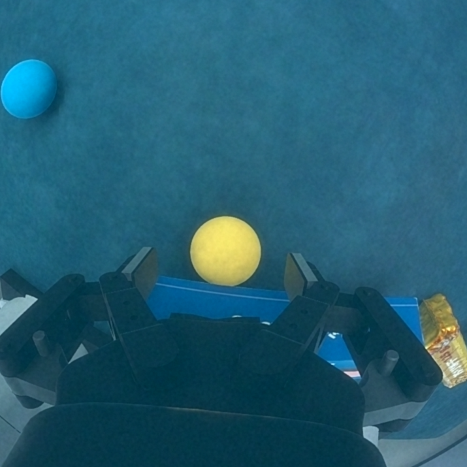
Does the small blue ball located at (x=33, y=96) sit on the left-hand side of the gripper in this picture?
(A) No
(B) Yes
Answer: B
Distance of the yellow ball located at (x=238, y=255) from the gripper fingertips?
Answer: 0.5 in
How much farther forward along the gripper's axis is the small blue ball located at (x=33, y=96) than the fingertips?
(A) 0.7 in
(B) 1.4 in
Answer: A
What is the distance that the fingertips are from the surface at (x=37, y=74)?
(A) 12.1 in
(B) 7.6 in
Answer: B
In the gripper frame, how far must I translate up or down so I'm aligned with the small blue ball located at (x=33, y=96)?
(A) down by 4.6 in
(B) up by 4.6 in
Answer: B
